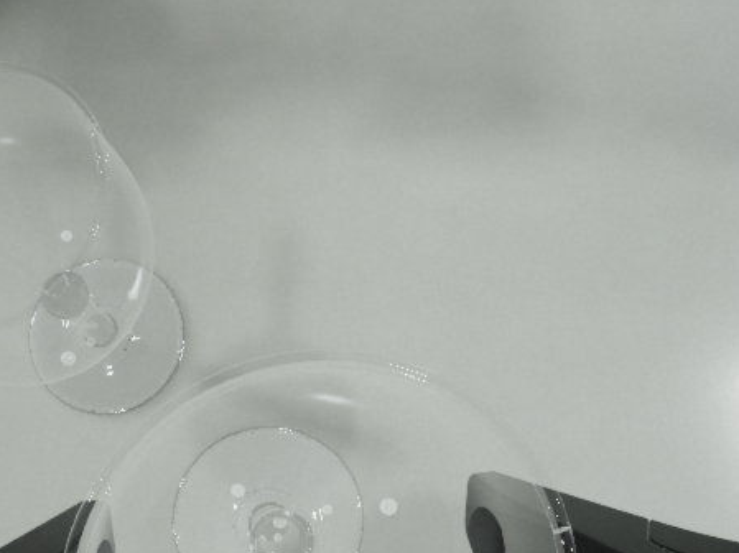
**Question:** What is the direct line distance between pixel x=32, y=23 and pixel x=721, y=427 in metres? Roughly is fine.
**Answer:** Approx. 0.33 m

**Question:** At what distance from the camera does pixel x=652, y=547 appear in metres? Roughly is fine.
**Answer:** Approx. 0.07 m

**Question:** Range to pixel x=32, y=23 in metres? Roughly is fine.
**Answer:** Approx. 0.26 m

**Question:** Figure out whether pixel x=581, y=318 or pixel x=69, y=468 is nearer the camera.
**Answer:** Pixel x=69, y=468

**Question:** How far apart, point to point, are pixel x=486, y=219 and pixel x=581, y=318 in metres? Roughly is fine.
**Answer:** Approx. 0.05 m

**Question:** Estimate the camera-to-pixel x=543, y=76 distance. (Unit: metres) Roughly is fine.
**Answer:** Approx. 0.29 m

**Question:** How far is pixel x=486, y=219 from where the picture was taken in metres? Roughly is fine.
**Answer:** Approx. 0.27 m

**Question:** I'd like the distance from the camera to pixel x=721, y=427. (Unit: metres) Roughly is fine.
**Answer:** Approx. 0.27 m

